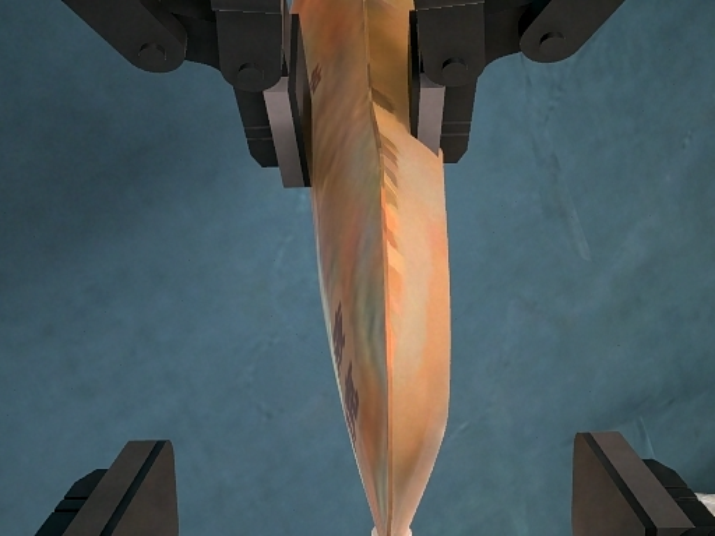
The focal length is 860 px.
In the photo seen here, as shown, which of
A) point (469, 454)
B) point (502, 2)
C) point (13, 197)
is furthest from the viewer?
point (469, 454)

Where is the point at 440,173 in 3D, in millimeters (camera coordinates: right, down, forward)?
(19, -21, 192)

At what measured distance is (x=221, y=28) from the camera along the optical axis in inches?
6.27

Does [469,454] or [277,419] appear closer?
[277,419]

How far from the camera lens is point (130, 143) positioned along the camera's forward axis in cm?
35.7

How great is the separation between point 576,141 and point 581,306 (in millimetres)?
88

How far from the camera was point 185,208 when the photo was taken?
368mm

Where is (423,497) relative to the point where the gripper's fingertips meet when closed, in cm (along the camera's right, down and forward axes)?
(3.0, 7.6, 27.5)

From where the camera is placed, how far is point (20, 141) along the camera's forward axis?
1.113 feet

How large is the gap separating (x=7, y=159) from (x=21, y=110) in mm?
20

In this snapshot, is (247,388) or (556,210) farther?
(556,210)

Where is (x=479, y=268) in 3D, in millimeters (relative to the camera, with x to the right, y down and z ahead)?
(62, 0, 434)

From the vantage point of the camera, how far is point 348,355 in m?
0.157

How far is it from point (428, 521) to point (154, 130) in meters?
0.231

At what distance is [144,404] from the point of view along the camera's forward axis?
366mm

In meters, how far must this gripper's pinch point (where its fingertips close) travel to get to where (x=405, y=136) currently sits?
0.075

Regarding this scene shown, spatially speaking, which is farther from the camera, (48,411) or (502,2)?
(48,411)

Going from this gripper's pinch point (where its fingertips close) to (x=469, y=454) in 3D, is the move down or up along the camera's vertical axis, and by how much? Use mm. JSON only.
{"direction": "down", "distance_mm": 56}

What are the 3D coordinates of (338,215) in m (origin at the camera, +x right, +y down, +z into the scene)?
(-0.004, -0.011, 0.175)

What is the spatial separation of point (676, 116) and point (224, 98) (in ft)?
0.856

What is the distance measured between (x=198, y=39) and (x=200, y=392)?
0.233m

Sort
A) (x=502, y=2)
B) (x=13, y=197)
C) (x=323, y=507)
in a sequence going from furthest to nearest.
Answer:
(x=323, y=507)
(x=13, y=197)
(x=502, y=2)

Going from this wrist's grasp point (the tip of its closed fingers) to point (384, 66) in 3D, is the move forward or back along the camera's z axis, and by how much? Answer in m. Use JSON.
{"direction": "forward", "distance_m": 0.041}

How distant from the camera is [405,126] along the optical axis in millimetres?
188

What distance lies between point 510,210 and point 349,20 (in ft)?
0.832

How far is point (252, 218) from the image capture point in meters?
0.381

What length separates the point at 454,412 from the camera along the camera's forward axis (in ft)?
1.419
